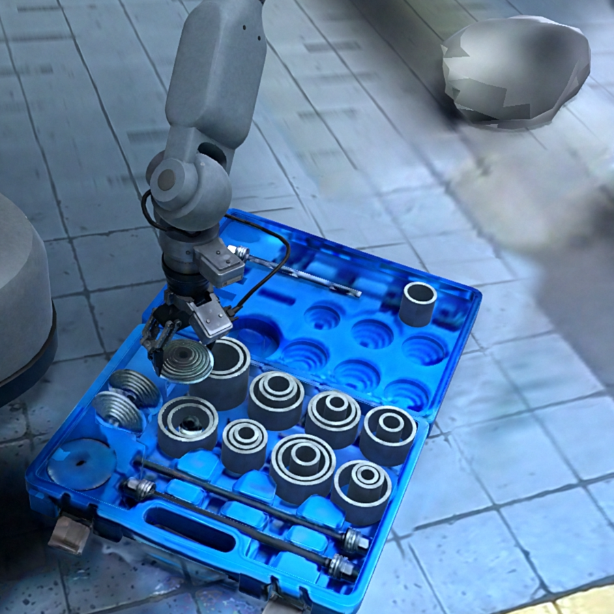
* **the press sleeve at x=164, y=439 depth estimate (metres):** 1.37
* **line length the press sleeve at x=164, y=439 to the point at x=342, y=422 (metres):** 0.25
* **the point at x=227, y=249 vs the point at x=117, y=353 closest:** point at x=227, y=249
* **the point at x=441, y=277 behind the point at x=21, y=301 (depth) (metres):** 0.40
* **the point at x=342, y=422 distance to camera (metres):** 1.40
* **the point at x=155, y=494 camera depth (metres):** 1.31
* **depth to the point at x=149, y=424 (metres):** 1.42
